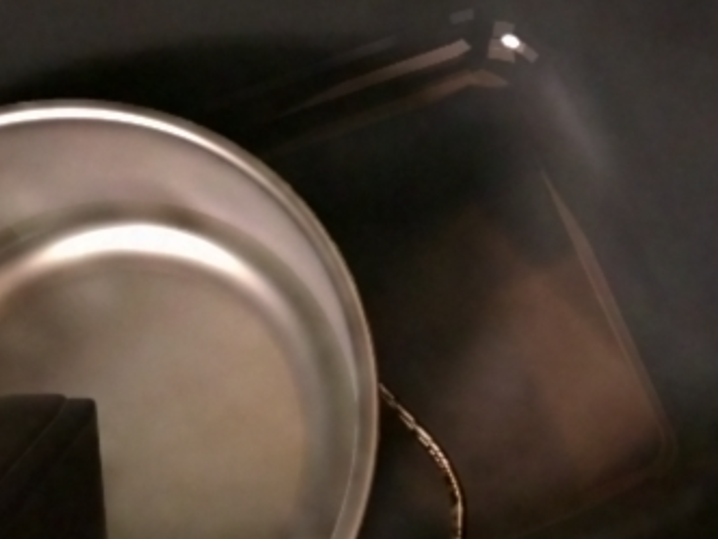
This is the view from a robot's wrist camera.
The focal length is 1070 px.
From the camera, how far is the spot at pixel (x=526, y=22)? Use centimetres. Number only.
25.4

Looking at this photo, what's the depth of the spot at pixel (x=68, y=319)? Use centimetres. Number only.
24.9

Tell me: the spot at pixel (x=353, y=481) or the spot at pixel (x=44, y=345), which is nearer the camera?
spot at pixel (x=353, y=481)

